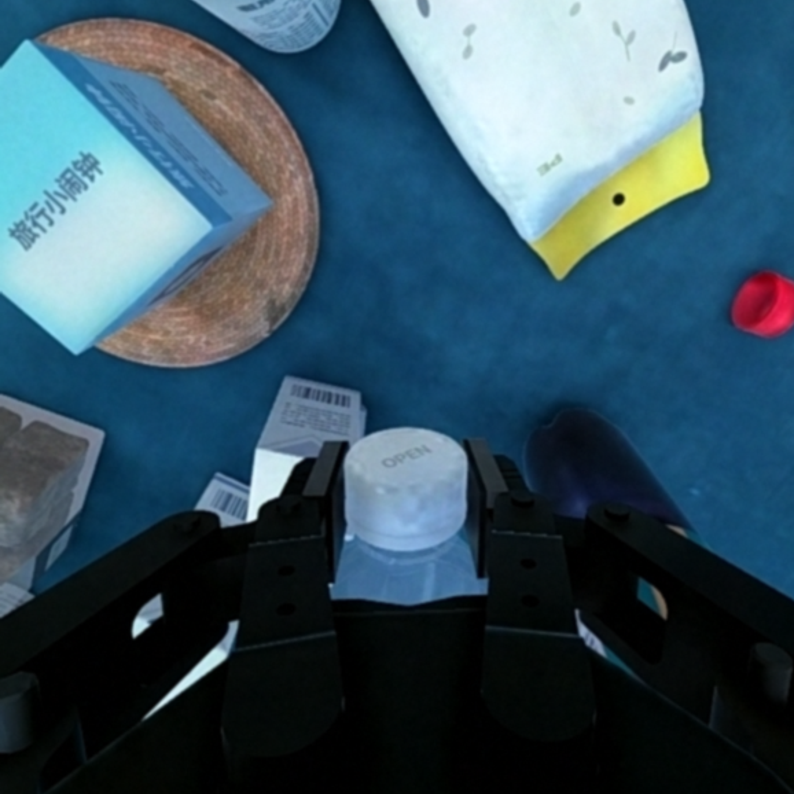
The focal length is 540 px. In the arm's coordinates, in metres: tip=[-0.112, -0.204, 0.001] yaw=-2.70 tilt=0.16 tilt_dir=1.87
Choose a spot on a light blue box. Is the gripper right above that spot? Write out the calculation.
Light blue box: at (114, 164)
Where the gripper would land: (406, 467)
Offset right in the image ≈ -0.090 m
Offset up in the image ≈ 0.080 m
Image right, in the arm's axes = (cos(yaw), sin(yaw)) = (cos(-2.70), sin(-2.70)) = (-0.904, -0.427)
Image up, in the arm's axes = (-sin(yaw), cos(yaw)) = (0.427, -0.904)
Move = offset right * image right + offset up * image up = -0.090 * (-0.904, -0.427) + 0.080 * (0.427, -0.904) = (0.116, -0.034) m
Target = tip + move = (-0.112, -0.204) + (0.116, -0.034) = (0.004, -0.238) m
Length of the move = sqrt(0.116^2 + (-0.034)^2) = 0.121 m
Lined up (within 0.02 m)? 0.121 >= 0.02, so no
